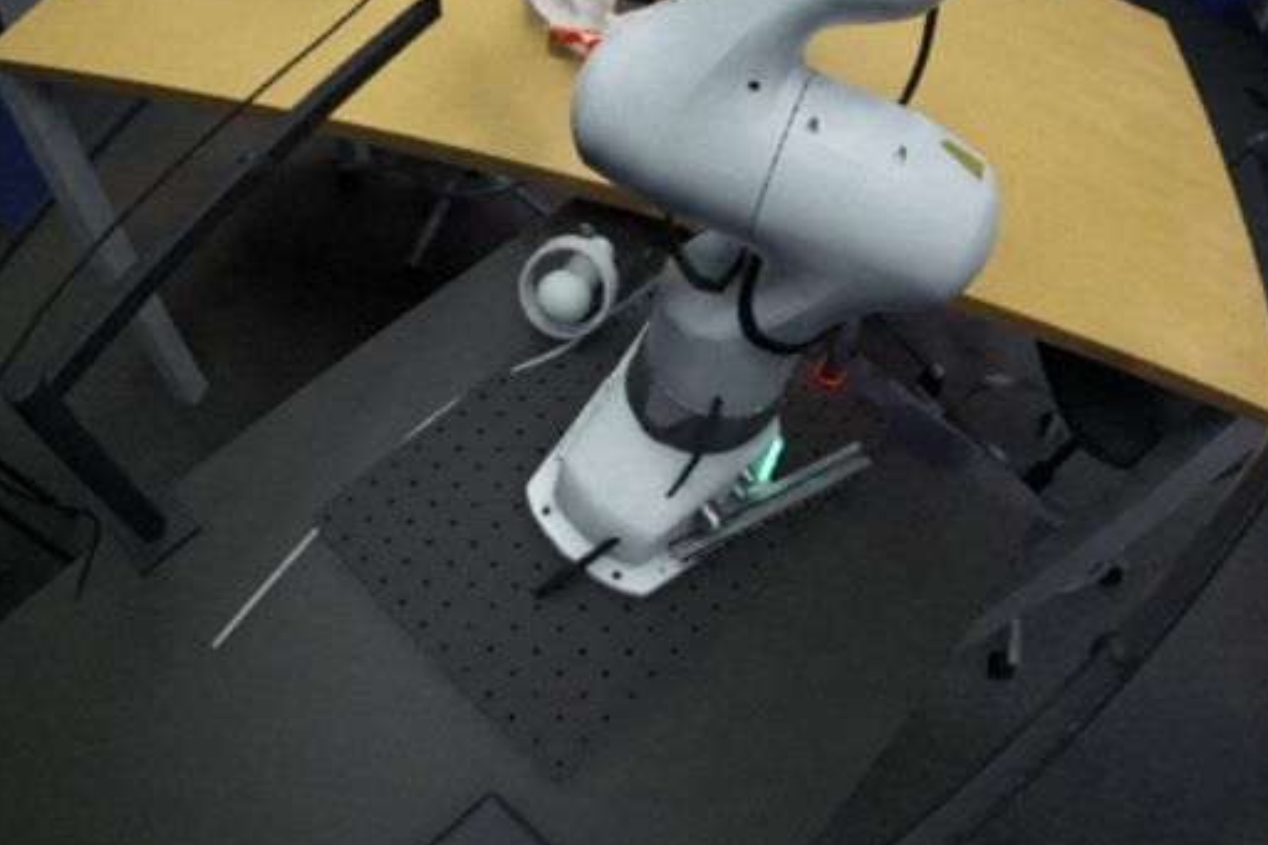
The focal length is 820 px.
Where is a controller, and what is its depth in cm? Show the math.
Position in the image: (575, 278)
Edge pixels: (538, 250), (605, 317)
Apparent span = √((605 − 538)² + (317 − 250)²) = 95 px
Physical span ≈ 8.9 cm
Depth = focal length × physical span ÷ apparent span = 820 × 8.9 ÷ 95 = 76.8 cm
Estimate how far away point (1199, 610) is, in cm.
152.7
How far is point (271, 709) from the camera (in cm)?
58.5
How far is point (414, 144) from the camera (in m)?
0.862
